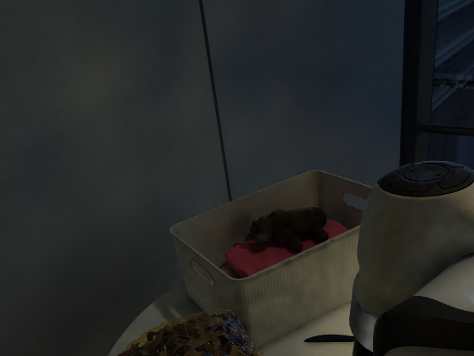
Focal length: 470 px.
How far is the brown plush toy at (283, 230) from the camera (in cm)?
96.0
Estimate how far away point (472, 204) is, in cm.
34.7
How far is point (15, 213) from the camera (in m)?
1.012
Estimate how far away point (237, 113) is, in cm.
134.9
